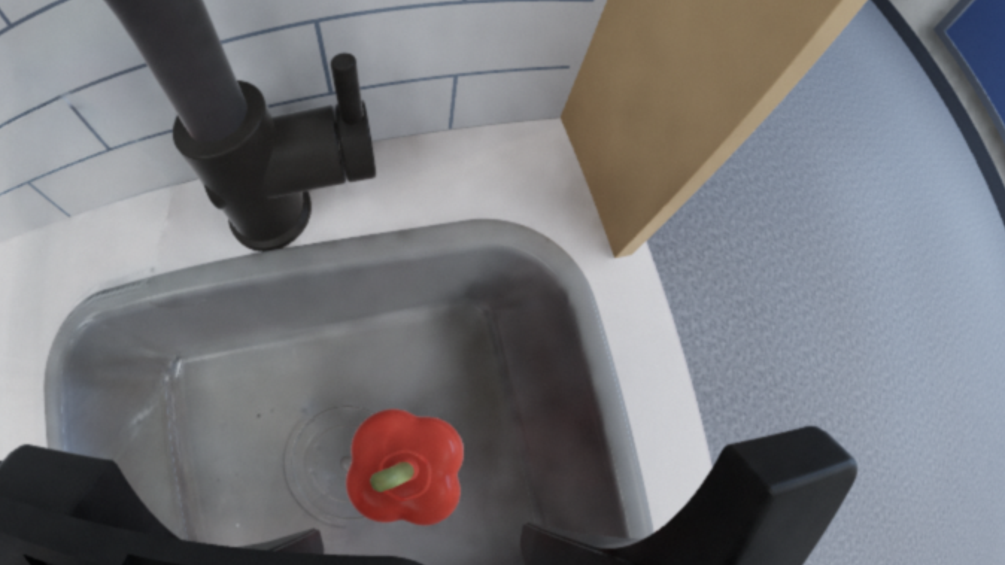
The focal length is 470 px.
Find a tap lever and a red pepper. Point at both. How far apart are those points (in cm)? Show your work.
Tap lever: pixel (351, 154), depth ≈ 14.8 cm
Red pepper: pixel (412, 470), depth ≈ 16.2 cm
Gap across the image ≈ 11.1 cm
Depth gap = 16.2 − 14.8 = 1.4 cm
Distance = √(gap across the image² + depth gap²) = √(11.1² + 1.4²) = 11.2 cm
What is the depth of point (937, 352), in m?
0.88
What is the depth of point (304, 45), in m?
0.14
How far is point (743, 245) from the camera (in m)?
0.93
